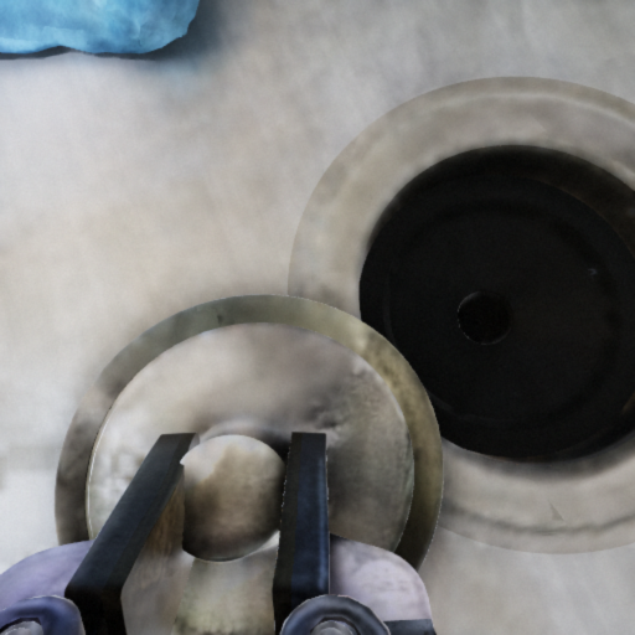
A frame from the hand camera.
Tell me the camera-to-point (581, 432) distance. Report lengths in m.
0.130
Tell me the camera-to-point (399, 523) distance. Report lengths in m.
0.093
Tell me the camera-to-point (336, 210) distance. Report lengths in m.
0.124
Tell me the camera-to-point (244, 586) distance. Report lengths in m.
0.090
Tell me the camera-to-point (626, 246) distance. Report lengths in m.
0.140
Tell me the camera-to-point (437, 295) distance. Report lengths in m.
0.150
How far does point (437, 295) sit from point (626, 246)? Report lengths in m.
0.058
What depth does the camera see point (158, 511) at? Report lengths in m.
0.067
